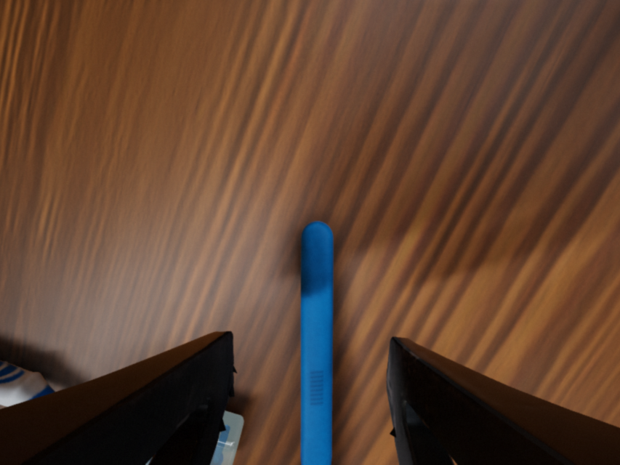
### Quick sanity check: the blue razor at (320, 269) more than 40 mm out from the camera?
Yes.

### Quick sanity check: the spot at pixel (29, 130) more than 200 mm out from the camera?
No.

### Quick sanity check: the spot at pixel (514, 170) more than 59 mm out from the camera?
Yes.

